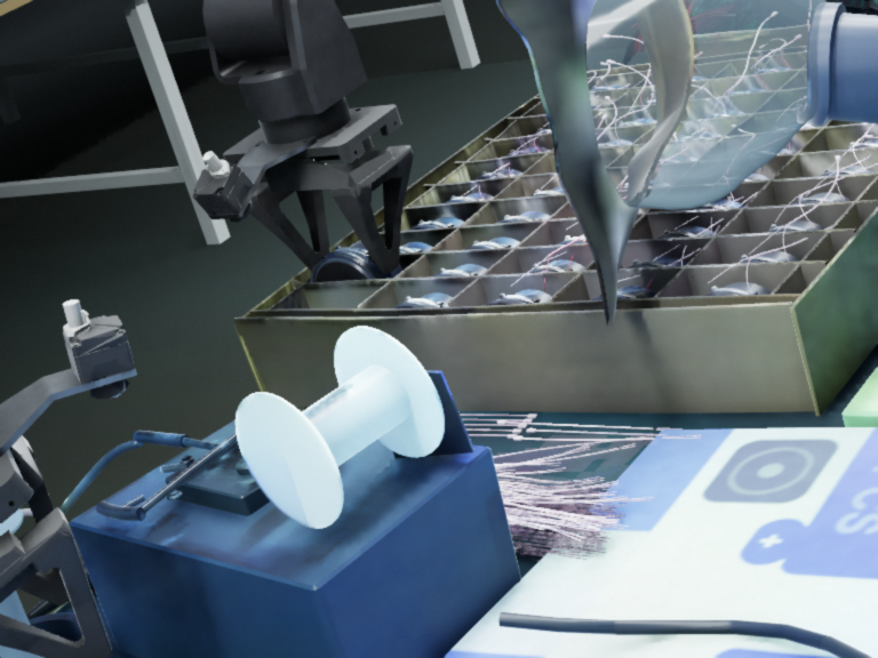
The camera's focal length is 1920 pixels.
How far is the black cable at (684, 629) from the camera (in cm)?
87.1
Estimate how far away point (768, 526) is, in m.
0.924
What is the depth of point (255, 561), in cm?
88.2
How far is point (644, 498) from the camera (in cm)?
97.8
